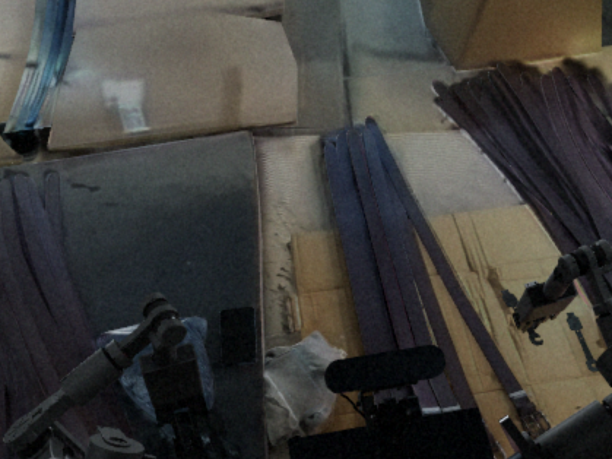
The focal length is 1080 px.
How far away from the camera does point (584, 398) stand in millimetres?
2178

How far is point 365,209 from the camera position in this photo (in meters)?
2.642

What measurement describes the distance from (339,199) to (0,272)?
2.650 feet

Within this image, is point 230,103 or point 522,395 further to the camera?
point 230,103

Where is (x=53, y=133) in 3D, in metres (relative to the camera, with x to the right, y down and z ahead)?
(-0.664, -0.253, 2.962)

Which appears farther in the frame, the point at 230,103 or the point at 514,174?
the point at 230,103

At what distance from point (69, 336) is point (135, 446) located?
0.903 meters

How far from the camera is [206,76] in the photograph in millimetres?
3127

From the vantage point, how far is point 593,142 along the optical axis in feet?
9.123

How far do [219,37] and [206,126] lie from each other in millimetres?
478

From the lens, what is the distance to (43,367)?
2.288 m

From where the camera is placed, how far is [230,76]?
3.122m

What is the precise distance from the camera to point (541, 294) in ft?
6.613

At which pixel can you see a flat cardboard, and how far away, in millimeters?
(130, 78), 3145 millimeters

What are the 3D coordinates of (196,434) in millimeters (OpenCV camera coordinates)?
(-204, 386, 2065)

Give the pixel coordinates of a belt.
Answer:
(412, 214)

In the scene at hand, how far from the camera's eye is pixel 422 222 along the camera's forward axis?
2.637 m

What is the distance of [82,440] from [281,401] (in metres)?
0.386

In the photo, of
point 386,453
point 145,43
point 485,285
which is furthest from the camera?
point 145,43
